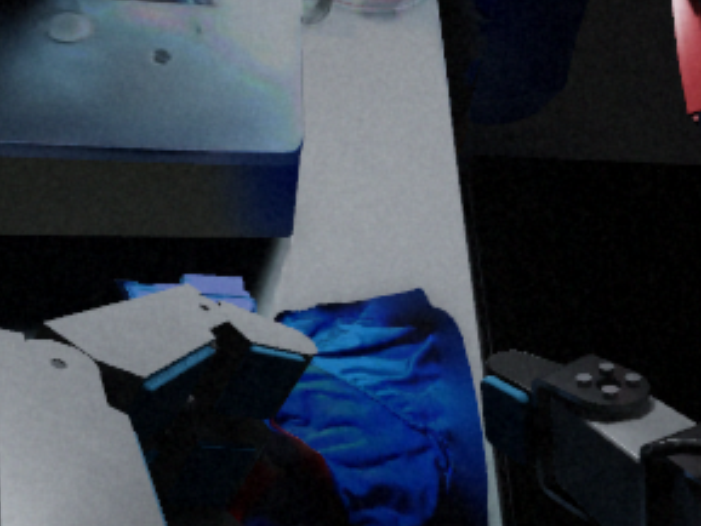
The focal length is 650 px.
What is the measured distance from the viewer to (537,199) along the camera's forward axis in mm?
852

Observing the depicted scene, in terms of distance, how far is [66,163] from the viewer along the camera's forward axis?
0.951 feet

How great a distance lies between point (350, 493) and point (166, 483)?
0.13 m

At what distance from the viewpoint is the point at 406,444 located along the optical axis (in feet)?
1.04

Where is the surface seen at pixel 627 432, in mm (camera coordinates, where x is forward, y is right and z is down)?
(137, 61, 38)

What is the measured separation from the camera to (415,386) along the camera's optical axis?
0.33 meters

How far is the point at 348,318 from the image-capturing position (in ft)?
1.10

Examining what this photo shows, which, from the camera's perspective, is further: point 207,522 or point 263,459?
point 263,459

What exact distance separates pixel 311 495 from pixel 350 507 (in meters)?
0.02

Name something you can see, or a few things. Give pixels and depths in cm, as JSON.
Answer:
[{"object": "sewing machine", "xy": [40, 202], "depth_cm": 32.0}]

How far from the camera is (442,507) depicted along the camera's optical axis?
309mm

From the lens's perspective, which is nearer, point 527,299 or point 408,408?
point 408,408

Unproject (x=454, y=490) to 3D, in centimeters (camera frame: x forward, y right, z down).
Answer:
(31.2, 5.2, 11.2)

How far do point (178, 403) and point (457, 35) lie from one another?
0.88m

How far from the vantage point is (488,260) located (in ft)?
2.65

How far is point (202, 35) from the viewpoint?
301mm

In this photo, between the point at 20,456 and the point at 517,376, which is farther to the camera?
the point at 517,376

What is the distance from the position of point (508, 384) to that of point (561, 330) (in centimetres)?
64.9
